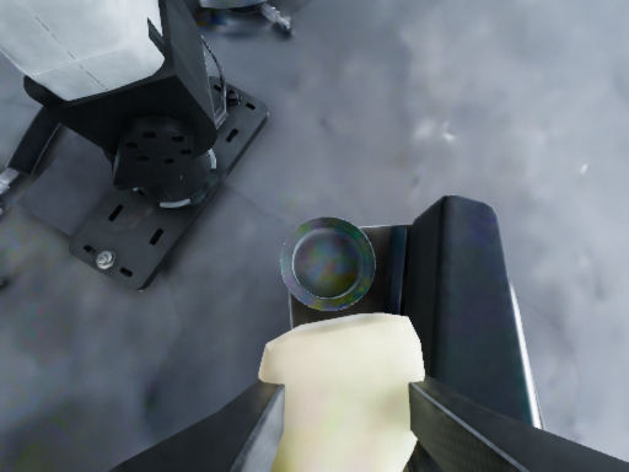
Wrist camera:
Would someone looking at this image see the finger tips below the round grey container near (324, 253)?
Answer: yes
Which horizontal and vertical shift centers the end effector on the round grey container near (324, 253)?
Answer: 0.2 centimetres left, 1.9 centimetres up
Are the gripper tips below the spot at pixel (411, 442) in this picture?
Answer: no
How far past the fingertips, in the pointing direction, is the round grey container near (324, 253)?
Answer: 6.9 centimetres
